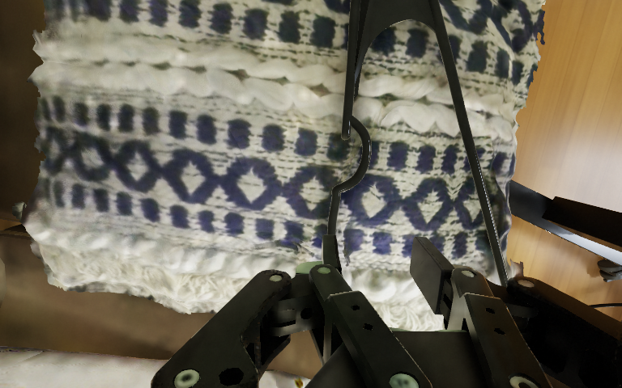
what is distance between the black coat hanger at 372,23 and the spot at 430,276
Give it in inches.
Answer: 5.6in.
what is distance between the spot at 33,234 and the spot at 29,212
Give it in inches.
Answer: 0.8in.
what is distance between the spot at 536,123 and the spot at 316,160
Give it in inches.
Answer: 32.6in.
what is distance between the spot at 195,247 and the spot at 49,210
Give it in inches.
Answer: 4.7in.
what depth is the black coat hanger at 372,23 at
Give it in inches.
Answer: 7.1in.
